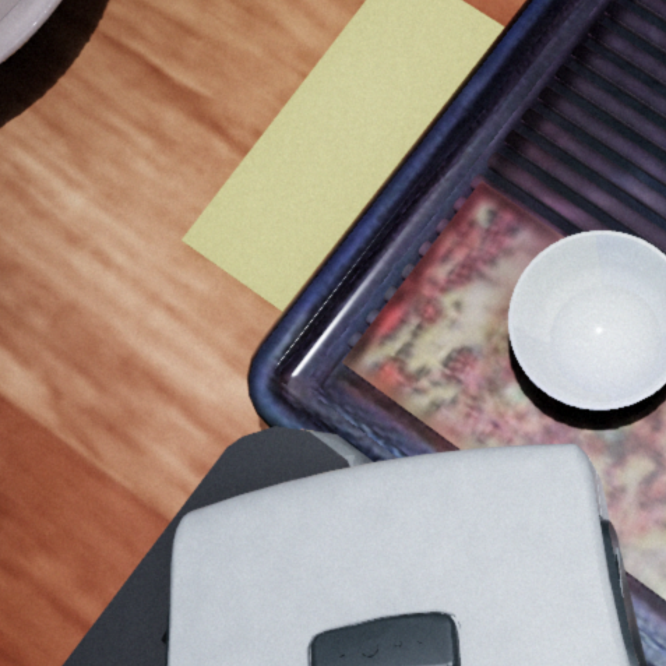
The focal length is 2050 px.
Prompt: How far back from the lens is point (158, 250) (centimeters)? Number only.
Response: 74.4

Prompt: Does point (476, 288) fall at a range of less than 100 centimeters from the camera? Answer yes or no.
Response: Yes.

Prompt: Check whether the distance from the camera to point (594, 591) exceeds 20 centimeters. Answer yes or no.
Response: Yes.

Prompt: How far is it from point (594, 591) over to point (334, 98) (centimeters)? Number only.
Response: 47.7

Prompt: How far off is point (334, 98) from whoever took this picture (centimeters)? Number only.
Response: 74.3

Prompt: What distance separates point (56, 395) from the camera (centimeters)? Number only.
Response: 73.8

